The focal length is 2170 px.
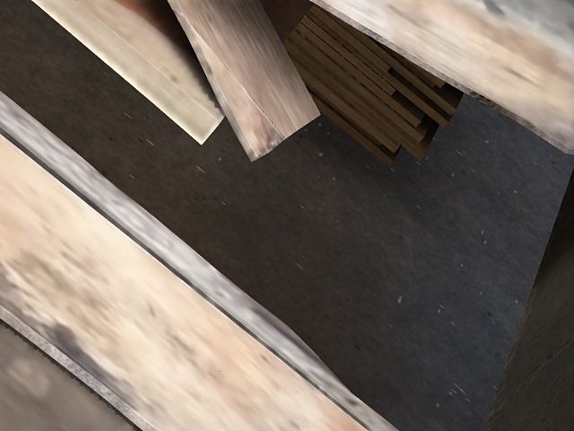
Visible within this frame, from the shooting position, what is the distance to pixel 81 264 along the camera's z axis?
0.613 m

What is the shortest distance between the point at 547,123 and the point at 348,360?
4.590 feet

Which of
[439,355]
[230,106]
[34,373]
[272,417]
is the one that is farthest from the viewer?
[439,355]

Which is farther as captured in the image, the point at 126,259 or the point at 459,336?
the point at 459,336

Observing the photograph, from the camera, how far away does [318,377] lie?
0.645 m

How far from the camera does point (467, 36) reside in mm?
684

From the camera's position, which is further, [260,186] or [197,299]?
[260,186]

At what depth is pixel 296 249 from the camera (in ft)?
7.045

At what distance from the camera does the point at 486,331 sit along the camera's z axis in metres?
2.264

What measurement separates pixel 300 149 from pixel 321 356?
1.030ft

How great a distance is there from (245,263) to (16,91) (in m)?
0.271

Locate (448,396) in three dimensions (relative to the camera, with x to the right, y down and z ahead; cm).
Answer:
(15.9, 17.8, 213.5)

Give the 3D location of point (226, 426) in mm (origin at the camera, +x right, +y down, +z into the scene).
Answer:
(-17, 59, 604)

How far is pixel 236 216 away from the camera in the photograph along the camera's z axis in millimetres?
2121

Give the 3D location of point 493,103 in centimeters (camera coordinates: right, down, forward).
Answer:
(6.4, -3.5, 67.3)

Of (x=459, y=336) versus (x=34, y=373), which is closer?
(x=34, y=373)

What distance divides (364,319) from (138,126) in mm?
292

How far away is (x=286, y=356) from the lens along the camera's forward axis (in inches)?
25.28

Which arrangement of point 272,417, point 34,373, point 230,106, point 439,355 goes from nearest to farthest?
1. point 34,373
2. point 272,417
3. point 230,106
4. point 439,355

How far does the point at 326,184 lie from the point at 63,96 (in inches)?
12.94

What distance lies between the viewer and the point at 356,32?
2.213 metres

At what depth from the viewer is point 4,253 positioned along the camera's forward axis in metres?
0.595

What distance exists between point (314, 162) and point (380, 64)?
13.5cm
